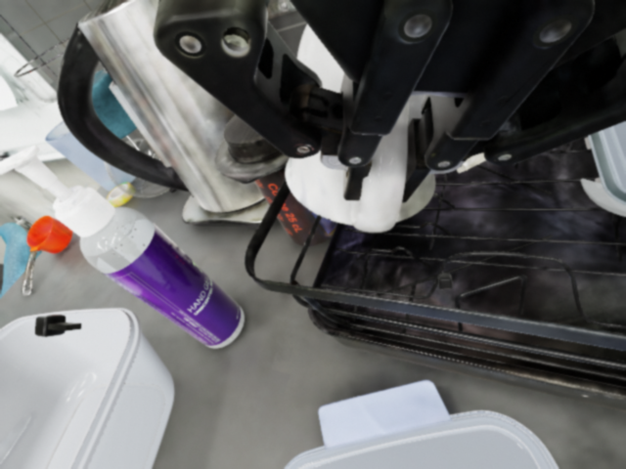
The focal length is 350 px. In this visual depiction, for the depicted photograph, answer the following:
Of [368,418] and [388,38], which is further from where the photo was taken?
[368,418]

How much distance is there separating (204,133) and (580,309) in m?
0.33

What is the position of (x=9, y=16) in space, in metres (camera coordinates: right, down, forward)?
(-0.438, -0.315, 0.498)

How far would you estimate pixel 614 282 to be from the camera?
0.22 metres

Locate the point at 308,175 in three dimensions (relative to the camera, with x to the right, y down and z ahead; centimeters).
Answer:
(-0.2, -3.2, 18.9)

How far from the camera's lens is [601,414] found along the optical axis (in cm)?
19.8

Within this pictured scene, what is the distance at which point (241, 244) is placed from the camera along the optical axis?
0.40 meters

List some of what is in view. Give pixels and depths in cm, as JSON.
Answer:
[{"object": "black dish rack", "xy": [607, 341], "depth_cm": 11.7}, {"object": "purple pump bottle", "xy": [207, 319], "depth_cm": 28.8}, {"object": "red measuring cup", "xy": [52, 234], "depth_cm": 51.8}]

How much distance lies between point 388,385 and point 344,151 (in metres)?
0.20

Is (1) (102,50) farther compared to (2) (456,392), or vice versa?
(1) (102,50)

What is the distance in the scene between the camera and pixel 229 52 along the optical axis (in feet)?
0.25

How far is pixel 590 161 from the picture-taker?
0.29m

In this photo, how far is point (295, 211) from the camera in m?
0.32

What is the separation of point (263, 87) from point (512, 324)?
12.1 centimetres

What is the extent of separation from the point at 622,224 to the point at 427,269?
13.7 centimetres

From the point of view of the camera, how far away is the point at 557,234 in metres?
0.26

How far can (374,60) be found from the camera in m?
0.07

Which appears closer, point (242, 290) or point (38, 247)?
point (242, 290)
